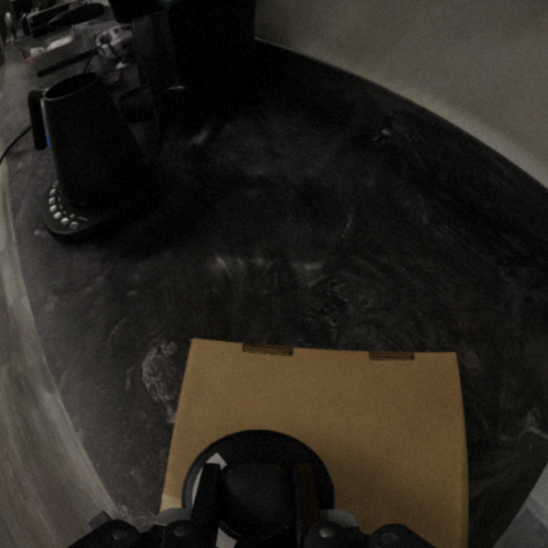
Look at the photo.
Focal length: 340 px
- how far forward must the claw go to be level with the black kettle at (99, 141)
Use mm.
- That'd be 244 millimetres.
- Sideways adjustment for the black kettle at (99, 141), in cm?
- 19.6 centimetres left, more or less.
